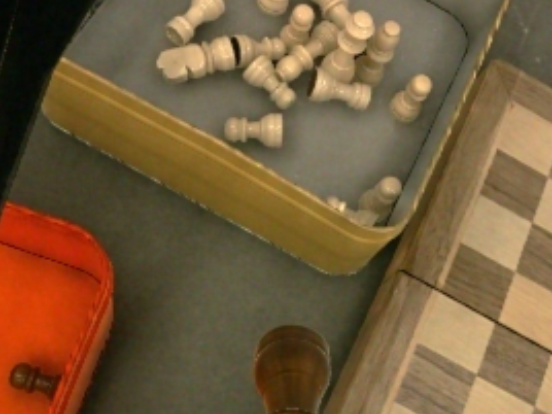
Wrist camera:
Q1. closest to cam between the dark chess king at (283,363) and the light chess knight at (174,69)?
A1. The dark chess king

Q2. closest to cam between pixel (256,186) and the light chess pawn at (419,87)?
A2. Pixel (256,186)

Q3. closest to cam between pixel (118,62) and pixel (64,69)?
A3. Pixel (64,69)

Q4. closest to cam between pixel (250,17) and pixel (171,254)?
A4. Pixel (171,254)

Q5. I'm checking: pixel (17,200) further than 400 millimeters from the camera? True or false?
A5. False

